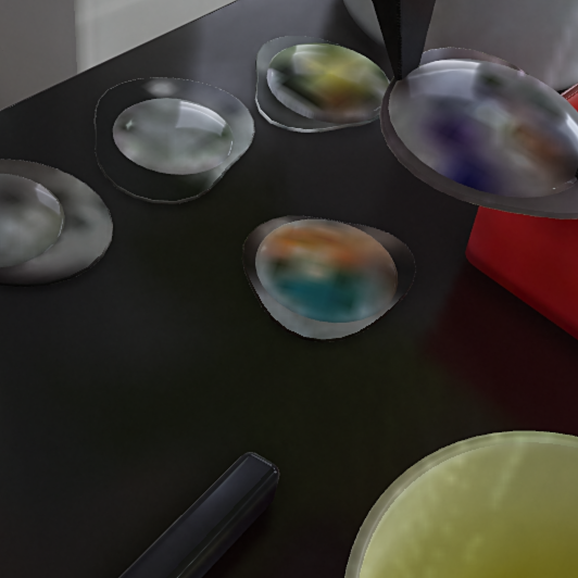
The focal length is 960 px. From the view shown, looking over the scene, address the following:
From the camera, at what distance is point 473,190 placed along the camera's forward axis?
220mm

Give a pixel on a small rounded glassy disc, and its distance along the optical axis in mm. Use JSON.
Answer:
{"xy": [286, 72], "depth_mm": 444}

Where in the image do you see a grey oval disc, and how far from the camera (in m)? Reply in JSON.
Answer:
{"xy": [27, 228], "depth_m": 0.357}

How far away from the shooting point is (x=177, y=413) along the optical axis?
0.315 meters

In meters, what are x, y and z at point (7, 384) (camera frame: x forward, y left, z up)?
(0.314, 0.090, -0.031)

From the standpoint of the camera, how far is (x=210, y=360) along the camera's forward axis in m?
0.332

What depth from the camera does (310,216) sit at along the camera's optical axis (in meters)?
0.390

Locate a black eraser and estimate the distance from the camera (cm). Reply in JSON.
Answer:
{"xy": [202, 525], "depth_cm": 26.8}

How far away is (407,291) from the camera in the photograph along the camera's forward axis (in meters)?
0.369

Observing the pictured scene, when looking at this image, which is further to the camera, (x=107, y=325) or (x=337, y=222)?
(x=337, y=222)

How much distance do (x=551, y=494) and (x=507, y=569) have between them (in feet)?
0.105

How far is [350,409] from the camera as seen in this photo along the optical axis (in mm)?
326

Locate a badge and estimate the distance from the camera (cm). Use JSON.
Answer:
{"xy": [468, 134], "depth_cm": 22.8}

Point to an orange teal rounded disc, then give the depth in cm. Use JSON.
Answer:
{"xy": [340, 299], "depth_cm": 35.5}

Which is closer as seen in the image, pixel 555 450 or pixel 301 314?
pixel 555 450

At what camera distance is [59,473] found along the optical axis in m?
0.294

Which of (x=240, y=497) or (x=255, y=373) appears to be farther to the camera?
(x=255, y=373)

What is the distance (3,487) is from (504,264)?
197 mm

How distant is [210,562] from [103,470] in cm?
4.8

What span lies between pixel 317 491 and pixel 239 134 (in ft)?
0.578

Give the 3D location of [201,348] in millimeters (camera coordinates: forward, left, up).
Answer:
(335, 30, -21)

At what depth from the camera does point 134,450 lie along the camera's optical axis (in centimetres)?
30.3
